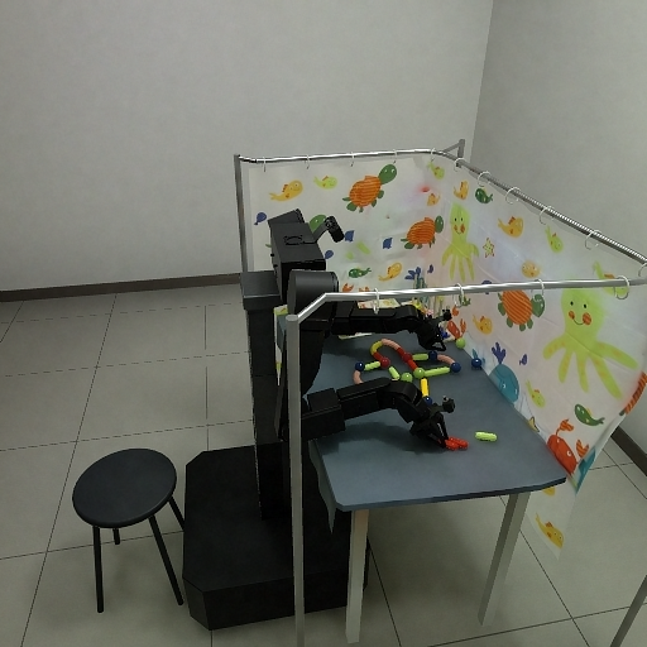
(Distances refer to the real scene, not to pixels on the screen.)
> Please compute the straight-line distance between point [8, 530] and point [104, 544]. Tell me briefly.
Around 1.3 ft, point to point.
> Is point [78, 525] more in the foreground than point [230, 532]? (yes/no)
no
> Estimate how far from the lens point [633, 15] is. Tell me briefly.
Depth: 7.4 ft.
